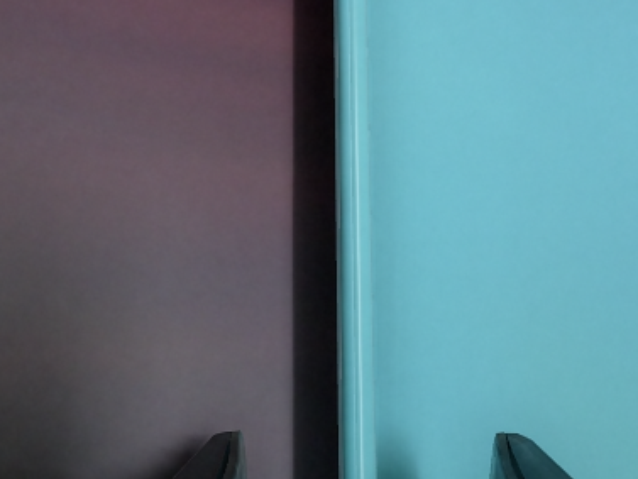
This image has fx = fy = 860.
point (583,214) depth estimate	0.147 m
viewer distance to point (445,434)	0.125 m
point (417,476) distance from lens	0.122 m
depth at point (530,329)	0.137 m
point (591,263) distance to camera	0.146 m
